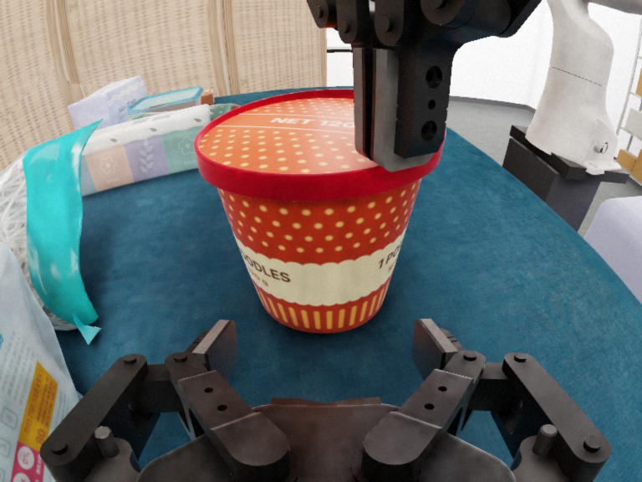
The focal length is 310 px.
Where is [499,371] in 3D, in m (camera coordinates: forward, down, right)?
(0.091, 0.046, 0.063)

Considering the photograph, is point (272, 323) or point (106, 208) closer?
point (272, 323)

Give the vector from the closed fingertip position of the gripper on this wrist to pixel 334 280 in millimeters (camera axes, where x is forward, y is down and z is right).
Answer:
(0, -27, 5)

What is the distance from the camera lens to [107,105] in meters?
0.444

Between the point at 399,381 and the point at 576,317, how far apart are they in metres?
0.158

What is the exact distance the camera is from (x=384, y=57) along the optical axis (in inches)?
2.81

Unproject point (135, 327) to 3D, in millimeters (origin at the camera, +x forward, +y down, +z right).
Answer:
(186, 61, -130)

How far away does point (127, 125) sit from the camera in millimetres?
320

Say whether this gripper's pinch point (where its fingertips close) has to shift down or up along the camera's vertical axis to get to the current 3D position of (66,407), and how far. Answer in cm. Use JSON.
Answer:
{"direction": "down", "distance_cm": 3.7}

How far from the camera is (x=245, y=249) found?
0.497 ft

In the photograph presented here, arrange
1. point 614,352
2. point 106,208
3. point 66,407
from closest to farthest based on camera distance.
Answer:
point 66,407 → point 614,352 → point 106,208

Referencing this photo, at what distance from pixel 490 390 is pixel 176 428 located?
154 mm

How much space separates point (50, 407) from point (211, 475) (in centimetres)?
11.4

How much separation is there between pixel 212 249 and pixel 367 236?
0.534 ft

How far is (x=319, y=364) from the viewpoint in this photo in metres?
0.171

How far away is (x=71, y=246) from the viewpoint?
0.157 meters

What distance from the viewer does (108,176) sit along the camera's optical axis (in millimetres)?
331

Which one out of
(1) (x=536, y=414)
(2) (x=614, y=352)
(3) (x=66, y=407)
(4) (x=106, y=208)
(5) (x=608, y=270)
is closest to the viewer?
(1) (x=536, y=414)

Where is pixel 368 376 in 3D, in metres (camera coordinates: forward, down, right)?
(0.164, 0.077, 0.027)

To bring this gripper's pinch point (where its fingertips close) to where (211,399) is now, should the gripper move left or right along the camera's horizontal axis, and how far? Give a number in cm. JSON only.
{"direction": "left", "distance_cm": 2.9}

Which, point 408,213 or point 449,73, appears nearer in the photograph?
point 449,73

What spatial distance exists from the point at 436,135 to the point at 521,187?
336mm

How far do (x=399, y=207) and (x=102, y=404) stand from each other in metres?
0.131

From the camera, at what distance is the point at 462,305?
20.0cm

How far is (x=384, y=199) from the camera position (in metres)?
0.119

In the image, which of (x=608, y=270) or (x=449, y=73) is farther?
(x=608, y=270)

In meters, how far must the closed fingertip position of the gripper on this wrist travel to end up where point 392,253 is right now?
0.053
